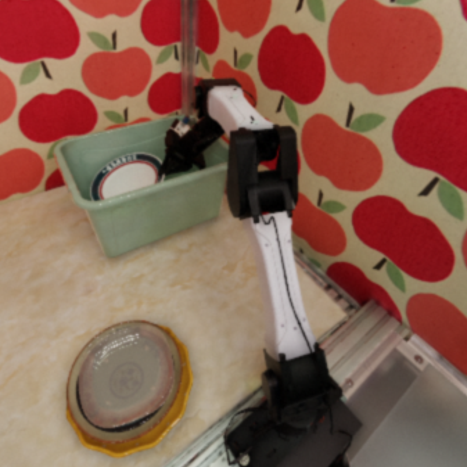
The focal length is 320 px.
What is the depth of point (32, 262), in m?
0.694
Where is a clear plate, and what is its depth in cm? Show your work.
Pixel: (121, 379)
Edges: (110, 329), (139, 416)
Apparent span = √((139 - 110)² + (416 - 329)²) = 92 px
Real span ≈ 14.0 cm
Depth = focal length × real span / apparent span = 320 × 14.0 / 92 = 48.7 cm
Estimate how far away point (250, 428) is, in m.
0.488
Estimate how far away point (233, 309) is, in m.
0.647
